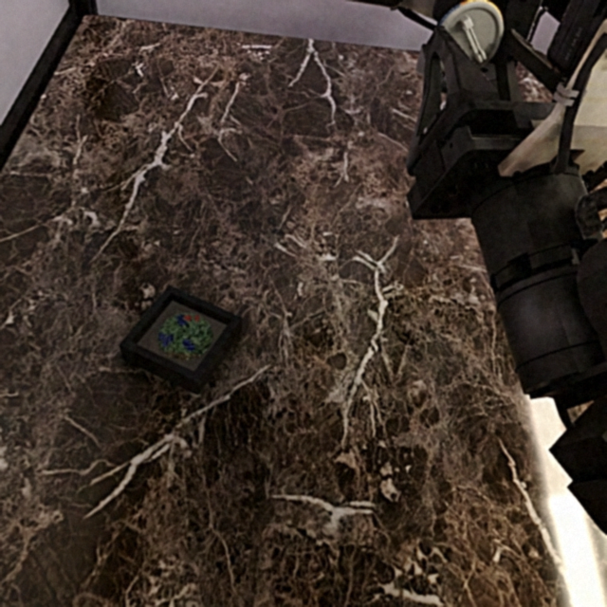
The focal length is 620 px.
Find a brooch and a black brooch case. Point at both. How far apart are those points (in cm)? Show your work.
Brooch: pixel (178, 340), depth ~ 49.0 cm
Black brooch case: pixel (134, 344), depth ~ 47.5 cm
Gap across the image ~ 3.1 cm
Depth gap = 49.0 - 47.5 = 1.5 cm
Total distance = sqrt(gap across the image**2 + depth gap**2) = sqrt(3.1**2 + 1.5**2) = 3.4 cm
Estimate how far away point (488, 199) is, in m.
0.307
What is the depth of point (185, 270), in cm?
55.3
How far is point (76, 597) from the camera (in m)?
0.382
